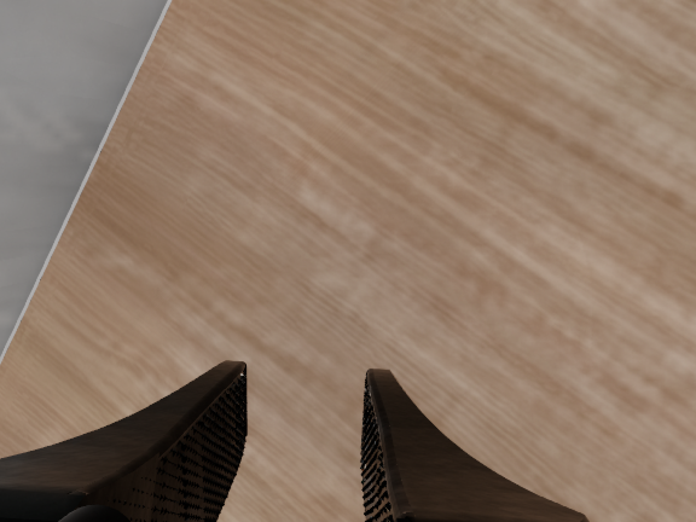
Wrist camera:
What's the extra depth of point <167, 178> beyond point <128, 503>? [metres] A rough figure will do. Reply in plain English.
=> I'd say 0.20 m.
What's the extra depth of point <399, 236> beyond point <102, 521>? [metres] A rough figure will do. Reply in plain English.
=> I'd say 0.18 m.
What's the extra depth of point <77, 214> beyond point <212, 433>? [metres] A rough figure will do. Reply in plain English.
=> I'd say 0.19 m.
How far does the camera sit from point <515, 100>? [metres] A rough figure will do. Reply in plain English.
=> 0.21 m from the camera.
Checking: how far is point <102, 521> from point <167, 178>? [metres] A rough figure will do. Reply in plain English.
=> Roughly 0.24 m.
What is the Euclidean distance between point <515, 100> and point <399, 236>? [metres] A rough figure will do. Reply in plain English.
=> Just about 0.08 m.
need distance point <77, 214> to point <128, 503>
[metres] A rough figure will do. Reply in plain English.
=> That's roughly 0.27 m.
